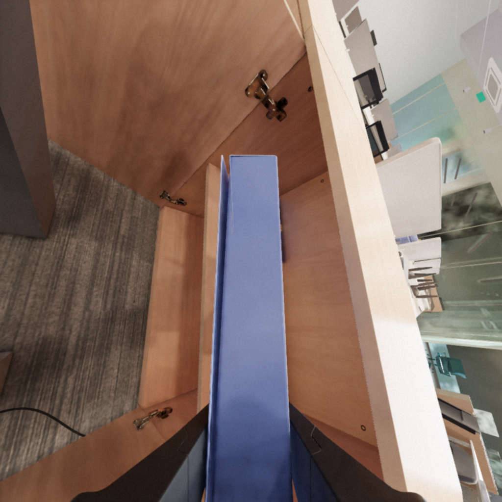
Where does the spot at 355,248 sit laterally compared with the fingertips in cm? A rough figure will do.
right: 13
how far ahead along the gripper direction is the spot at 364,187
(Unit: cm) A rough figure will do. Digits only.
23
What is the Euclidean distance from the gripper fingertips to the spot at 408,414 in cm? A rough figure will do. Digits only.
23
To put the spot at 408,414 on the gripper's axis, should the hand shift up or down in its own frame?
down
